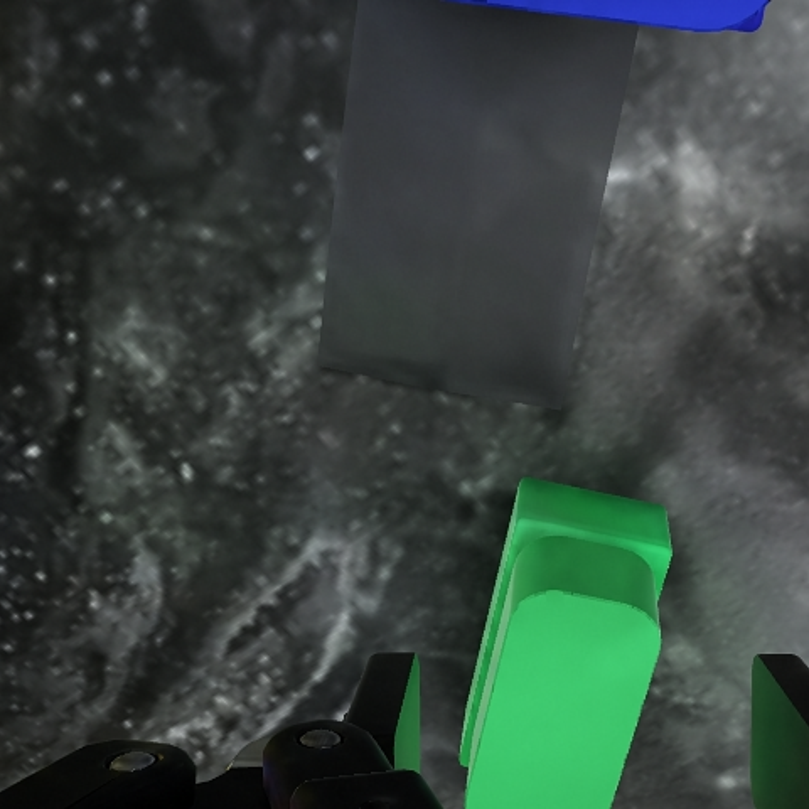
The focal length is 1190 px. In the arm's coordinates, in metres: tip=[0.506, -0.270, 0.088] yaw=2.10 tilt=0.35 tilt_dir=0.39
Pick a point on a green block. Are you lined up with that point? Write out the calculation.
Green block: pixel (543, 612)
Where the gripper would land: (582, 467)
Error right in the picture ≈ -0.007 m
Error up in the picture ≈ -0.011 m
Picture right, in the arm's axes = (cos(yaw), sin(yaw)) = (cos(2.10), sin(2.10)) = (-0.505, 0.863)
Picture up, in the arm's axes = (-sin(yaw), cos(yaw)) = (-0.863, -0.505)
Move = error right * picture right + error up * picture up = -0.007 * (-0.505, 0.863) + (-0.011) * (-0.863, -0.505) = (0.013, 0.000) m
New position = tip + move = (0.506, -0.270) + (0.013, 0.000) = (0.519, -0.270) m
Length of the move = sqrt(0.013^2 + 0.000^2) = 0.013 m
Lined up (within 0.02 m)? 0.013 < 0.02, so yes
